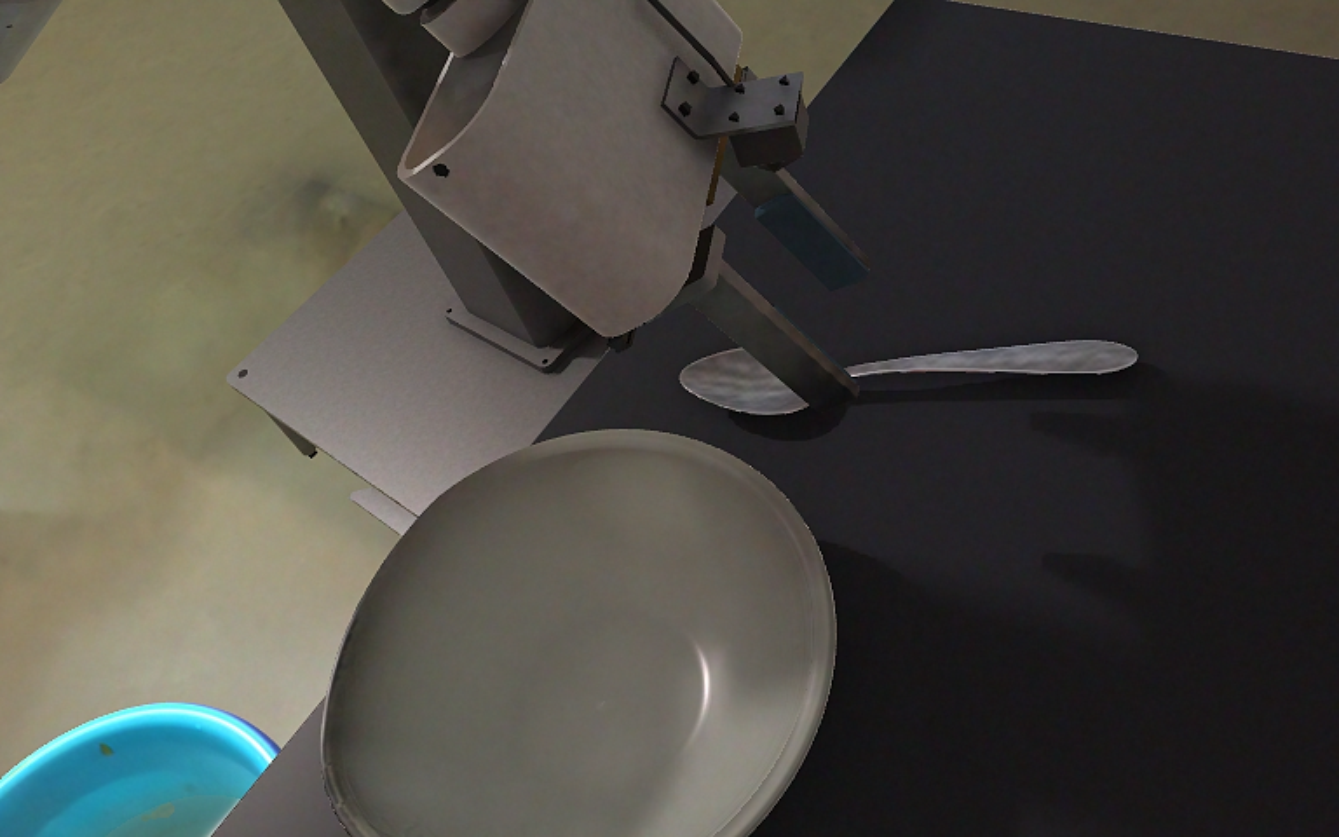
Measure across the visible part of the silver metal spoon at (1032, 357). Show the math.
Physical size ≈ 10.6 cm
Endpoints: (891, 360), (1136, 356)
Size in the image = √((1136 − 891)² + (360 − 356)²) = 245 px
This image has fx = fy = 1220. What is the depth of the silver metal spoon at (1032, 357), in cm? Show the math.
Depth = focal length × physical size / size in the image = 1220 × 10.6 / 245 = 52.8 cm
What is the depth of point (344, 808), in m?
0.46
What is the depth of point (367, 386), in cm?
133.8
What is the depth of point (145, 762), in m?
1.04
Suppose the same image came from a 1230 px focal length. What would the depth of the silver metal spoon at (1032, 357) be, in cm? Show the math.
Depth = focal length × physical size / size in the image = 1230 × 10.6 / 245 = 53.2 cm
